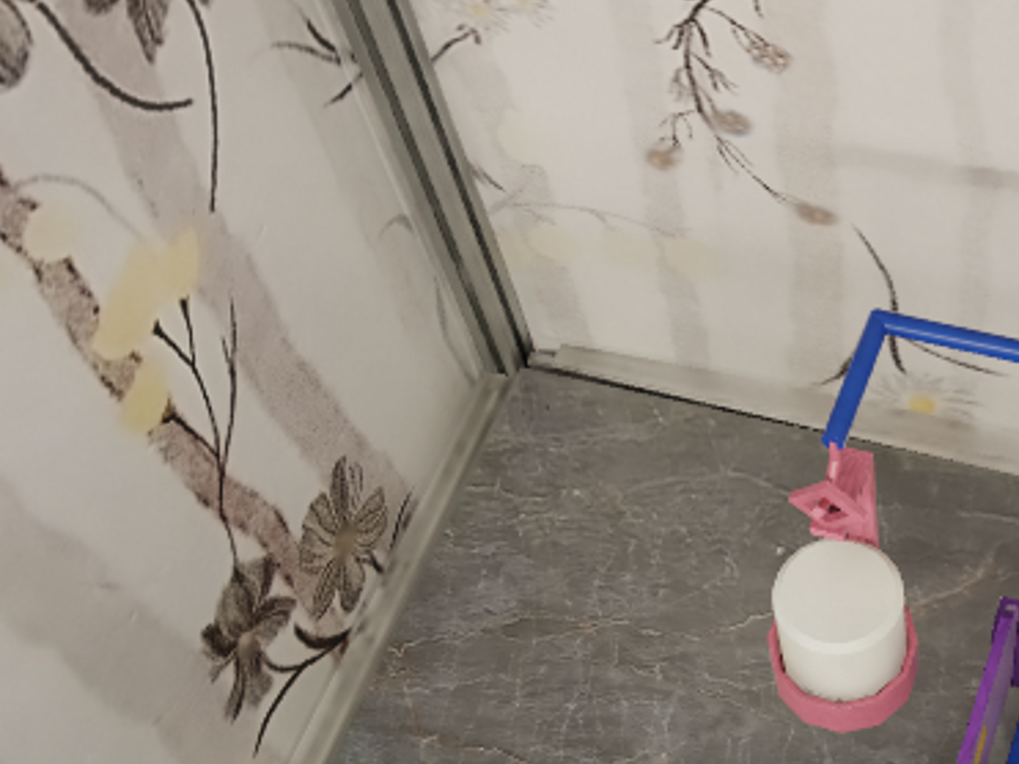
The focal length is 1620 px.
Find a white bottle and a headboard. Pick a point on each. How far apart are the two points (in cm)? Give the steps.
White bottle: at (814, 600), depth ≈ 78.4 cm
Headboard: at (987, 715), depth ≈ 81.1 cm
Gap in the image plane ≈ 10.7 cm
Depth gap = 81.1 − 78.4 = 2.7 cm
Distance = √(gap in the image plane² + depth gap²) = √(10.7² + 2.7²) = 11.0 cm
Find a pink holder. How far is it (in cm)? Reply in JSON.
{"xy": [855, 718], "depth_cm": 82.2}
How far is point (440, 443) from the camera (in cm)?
117.1
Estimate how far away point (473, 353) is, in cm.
118.5
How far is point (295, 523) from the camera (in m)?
1.014
